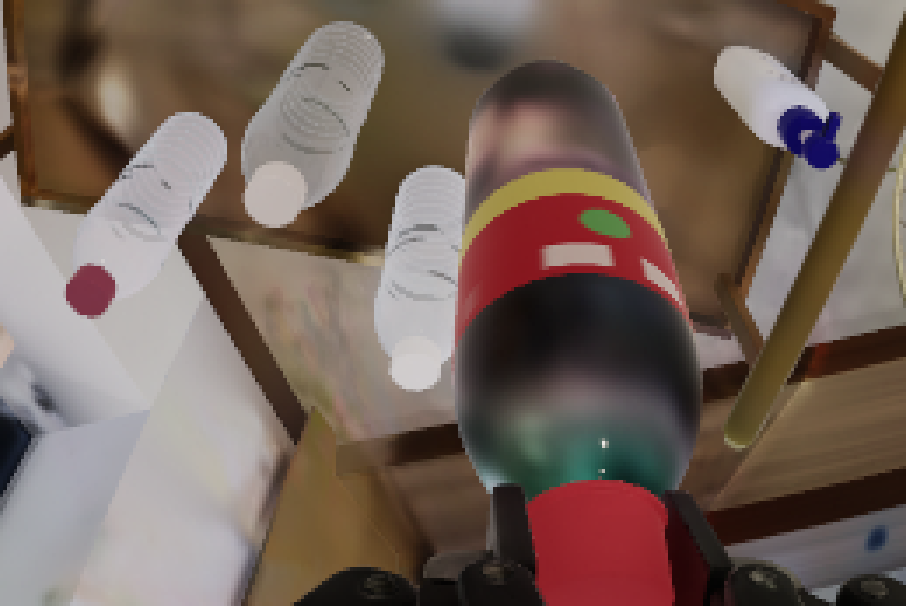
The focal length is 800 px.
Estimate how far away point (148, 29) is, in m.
0.559
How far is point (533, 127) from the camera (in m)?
0.242
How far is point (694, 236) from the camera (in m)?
0.663
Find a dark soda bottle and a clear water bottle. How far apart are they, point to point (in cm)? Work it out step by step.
Dark soda bottle: at (564, 338), depth ≈ 16.7 cm
Clear water bottle: at (316, 96), depth ≈ 43.1 cm
Gap in the image plane ≈ 17.9 cm
Depth gap = 43.1 - 16.7 = 26.4 cm
Total distance = √(gap in the image plane² + depth gap²) = √(17.9² + 26.4²) = 31.9 cm
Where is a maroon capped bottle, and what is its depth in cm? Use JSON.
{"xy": [166, 183], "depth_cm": 52.0}
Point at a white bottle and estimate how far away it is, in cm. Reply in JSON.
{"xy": [774, 85], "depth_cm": 46.8}
